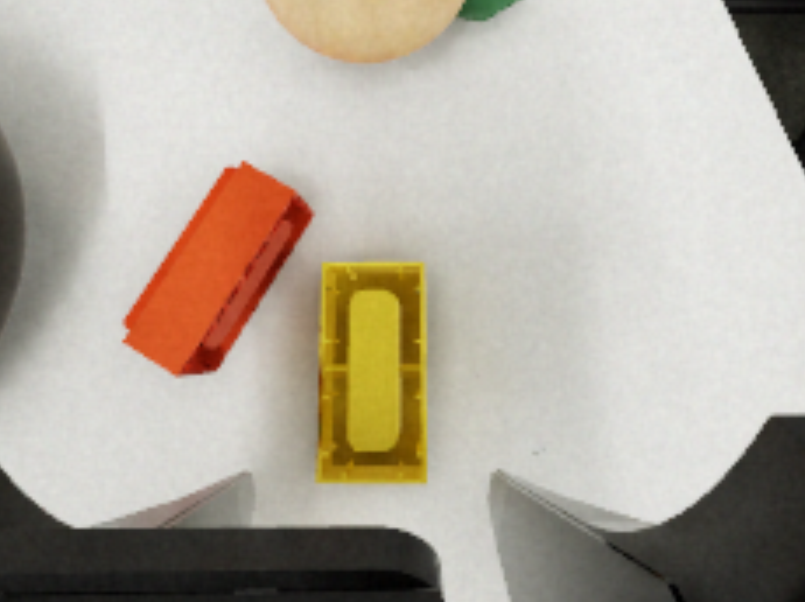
**How long is the red building block at column 243, row 222, measured along its longest visible side?**
62 mm

**How much is the width of the yellow building block at column 383, row 379?**
35 mm

**So how far is the red building block at column 243, row 222 from the yellow building block at column 383, row 379?**
62 mm

**How far away does the red building block at column 243, row 222 sit from the point where this was shot?**
172 mm

